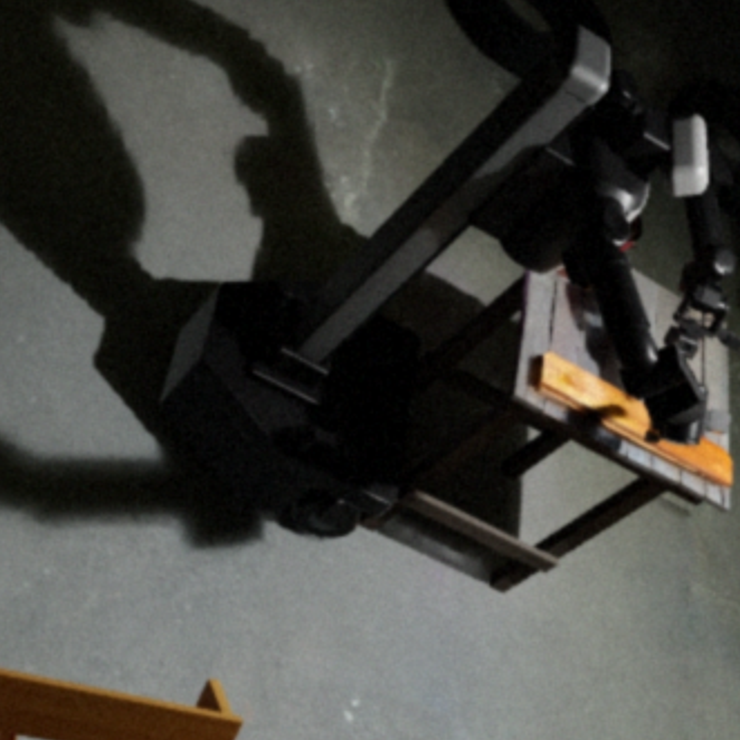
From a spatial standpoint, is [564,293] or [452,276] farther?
[452,276]

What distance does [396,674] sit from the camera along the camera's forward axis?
375.2 centimetres

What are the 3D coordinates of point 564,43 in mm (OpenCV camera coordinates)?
(381, -640, 2843)

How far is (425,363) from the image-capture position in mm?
4023

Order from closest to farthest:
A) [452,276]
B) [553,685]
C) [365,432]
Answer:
[365,432] → [553,685] → [452,276]

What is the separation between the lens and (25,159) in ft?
12.884

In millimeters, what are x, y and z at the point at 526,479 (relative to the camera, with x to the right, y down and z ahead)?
(473, 331, 4376)

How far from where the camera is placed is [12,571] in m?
3.301

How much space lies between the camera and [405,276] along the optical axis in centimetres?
330.2

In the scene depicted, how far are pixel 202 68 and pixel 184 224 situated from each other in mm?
642

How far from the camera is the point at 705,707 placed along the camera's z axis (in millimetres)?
4309

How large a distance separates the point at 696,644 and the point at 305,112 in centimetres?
207.0

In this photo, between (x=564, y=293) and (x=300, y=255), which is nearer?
(x=564, y=293)

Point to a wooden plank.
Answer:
(584,385)

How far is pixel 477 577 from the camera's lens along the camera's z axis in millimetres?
4070

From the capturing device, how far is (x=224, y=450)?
3.653 m

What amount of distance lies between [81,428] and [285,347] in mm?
550

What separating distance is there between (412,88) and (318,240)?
91.7 cm
